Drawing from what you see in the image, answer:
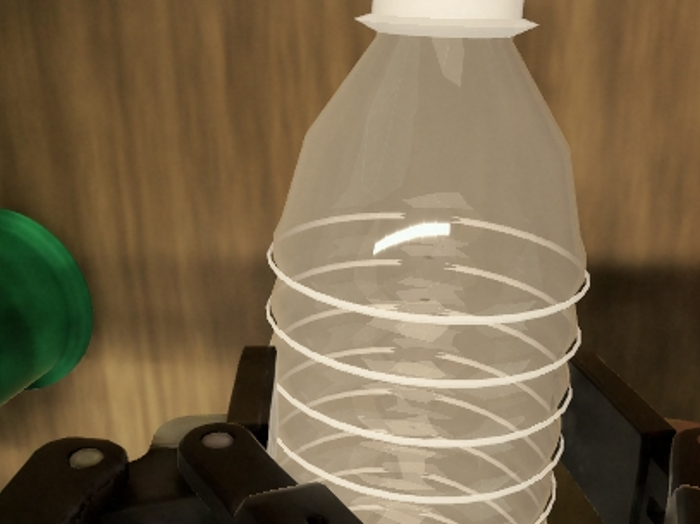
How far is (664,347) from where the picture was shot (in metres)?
0.192

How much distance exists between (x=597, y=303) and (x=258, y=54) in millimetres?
95

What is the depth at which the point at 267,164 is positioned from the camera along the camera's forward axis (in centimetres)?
18.9

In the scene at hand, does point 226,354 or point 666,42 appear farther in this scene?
point 226,354

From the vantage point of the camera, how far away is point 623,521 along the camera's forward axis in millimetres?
141

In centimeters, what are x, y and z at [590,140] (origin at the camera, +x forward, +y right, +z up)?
(17.9, 5.1, 2.6)

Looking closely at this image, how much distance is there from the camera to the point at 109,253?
20.2 centimetres

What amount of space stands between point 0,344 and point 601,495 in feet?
0.440

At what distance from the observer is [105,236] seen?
20.1 centimetres

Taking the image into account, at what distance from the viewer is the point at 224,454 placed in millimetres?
114

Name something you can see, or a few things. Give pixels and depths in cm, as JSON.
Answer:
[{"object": "clear plastic water bottle", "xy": [465, 150], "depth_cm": 13.1}]

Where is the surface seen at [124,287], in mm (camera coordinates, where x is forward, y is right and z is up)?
(205, -58, -7)

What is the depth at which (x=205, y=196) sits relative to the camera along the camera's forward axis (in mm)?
194

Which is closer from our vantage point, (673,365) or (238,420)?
(238,420)

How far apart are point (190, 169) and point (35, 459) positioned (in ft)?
0.316

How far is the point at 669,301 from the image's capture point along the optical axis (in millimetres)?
188

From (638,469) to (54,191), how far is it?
145 millimetres

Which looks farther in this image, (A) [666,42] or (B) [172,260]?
(B) [172,260]
